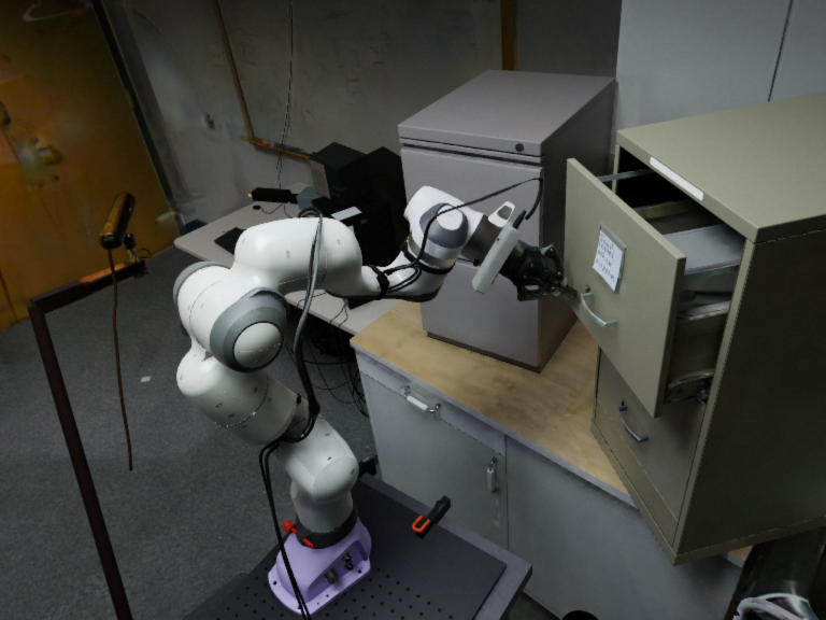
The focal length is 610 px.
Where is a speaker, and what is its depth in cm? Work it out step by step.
Location: (331, 181)
Endpoints: (314, 179), (368, 167)
Size in the image = sqrt((368 - 314)^2 + (179 - 167)^2) = 55 px
Real size: about 21.5 cm
Depth = focal length * real size / size in the image = 610 * 21.5 / 55 = 238.5 cm
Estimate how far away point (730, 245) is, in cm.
91.1
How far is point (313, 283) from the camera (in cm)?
79.1
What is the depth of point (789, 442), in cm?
106.8
